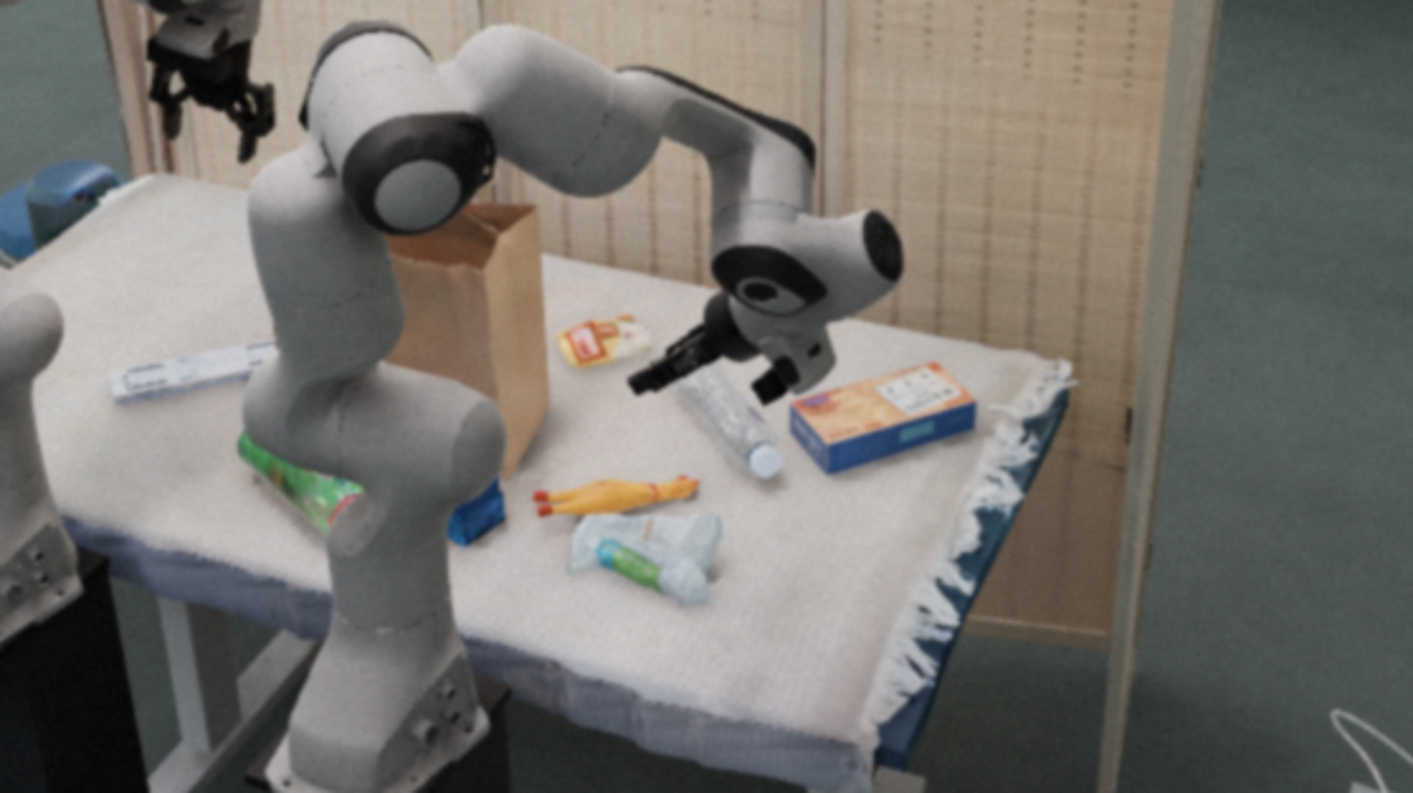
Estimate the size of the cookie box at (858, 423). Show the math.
Real span: about 21.4 cm
Edges: (798, 441), (969, 392)
Span in pixels = sqrt((969 - 798)^2 + (441 - 392)^2) = 178 px
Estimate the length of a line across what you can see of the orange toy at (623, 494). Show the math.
Real span: about 16.2 cm
Edges: (549, 501), (693, 489)
Span in pixels = sqrt((693 - 549)^2 + (501 - 489)^2) = 144 px
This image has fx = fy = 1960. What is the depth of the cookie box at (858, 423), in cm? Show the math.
Distance = focal length * real span / span in pixels = 1960 * 21.4 / 178 = 235.6 cm
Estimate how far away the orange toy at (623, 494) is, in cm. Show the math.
Distance = focal length * real span / span in pixels = 1960 * 16.2 / 144 = 220.5 cm
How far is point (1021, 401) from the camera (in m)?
2.386
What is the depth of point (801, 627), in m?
2.028
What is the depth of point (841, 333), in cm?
253.2
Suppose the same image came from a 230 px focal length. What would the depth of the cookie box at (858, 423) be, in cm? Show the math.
Distance = focal length * real span / span in pixels = 230 * 21.4 / 178 = 27.7 cm
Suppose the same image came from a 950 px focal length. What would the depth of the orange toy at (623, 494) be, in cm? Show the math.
Distance = focal length * real span / span in pixels = 950 * 16.2 / 144 = 106.9 cm
